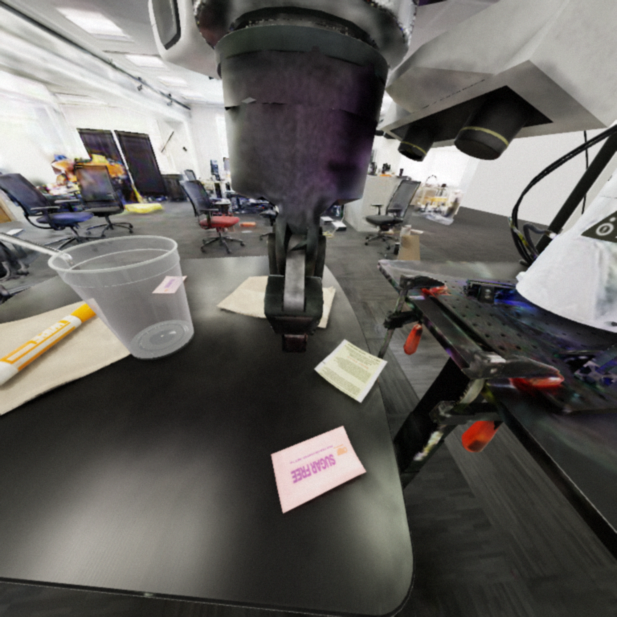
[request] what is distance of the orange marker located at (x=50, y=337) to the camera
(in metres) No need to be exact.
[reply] 0.23
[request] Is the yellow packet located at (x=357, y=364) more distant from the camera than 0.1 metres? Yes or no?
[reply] yes
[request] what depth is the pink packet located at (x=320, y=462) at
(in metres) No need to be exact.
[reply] 0.15
